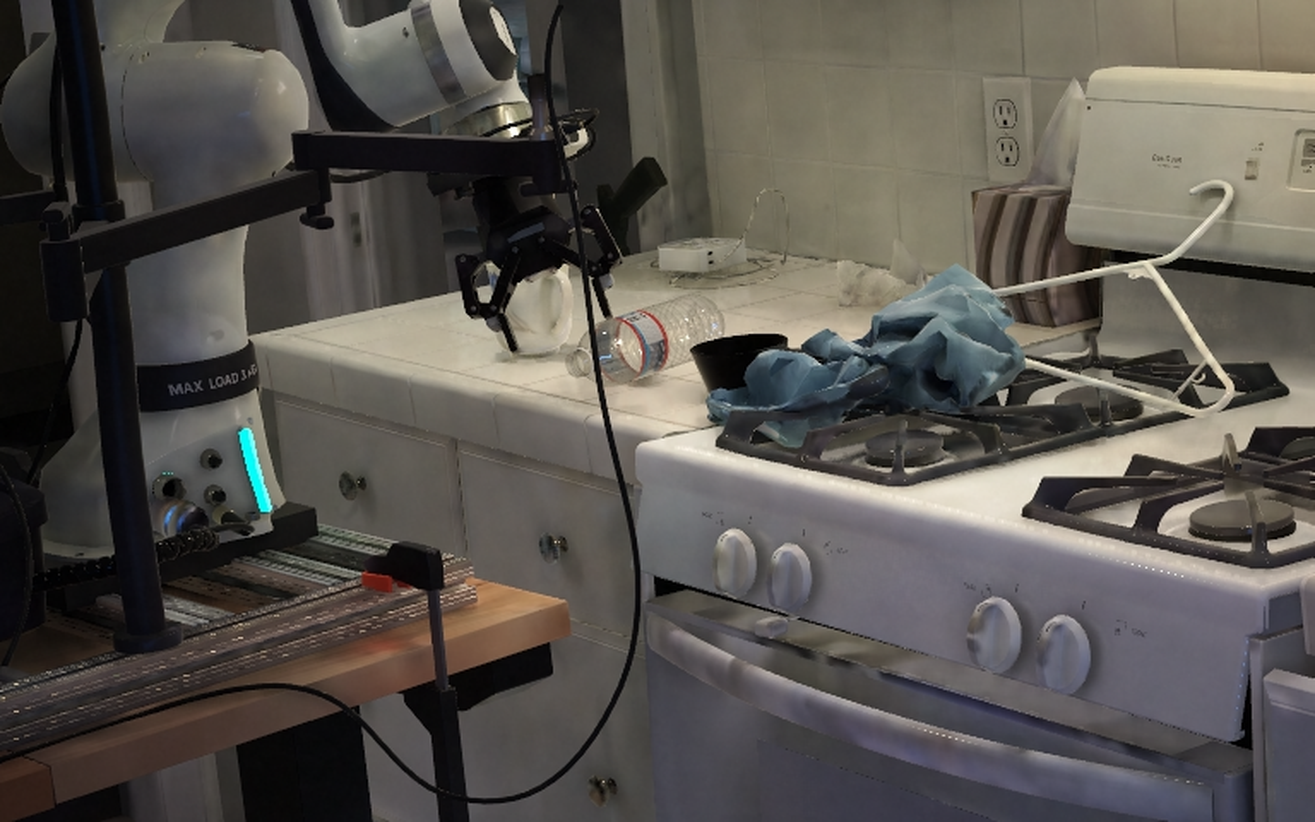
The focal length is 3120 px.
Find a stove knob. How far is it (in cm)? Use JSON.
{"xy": [1064, 641], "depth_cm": 226.5}
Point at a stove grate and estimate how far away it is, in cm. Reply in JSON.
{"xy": [1060, 434], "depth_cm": 264.6}
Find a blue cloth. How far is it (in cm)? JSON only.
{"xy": [927, 348], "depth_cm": 267.5}
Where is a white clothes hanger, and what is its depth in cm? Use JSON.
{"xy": [1141, 269], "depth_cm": 280.1}
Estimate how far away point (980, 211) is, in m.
3.11
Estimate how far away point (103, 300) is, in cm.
220.2
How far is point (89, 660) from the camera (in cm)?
224.1
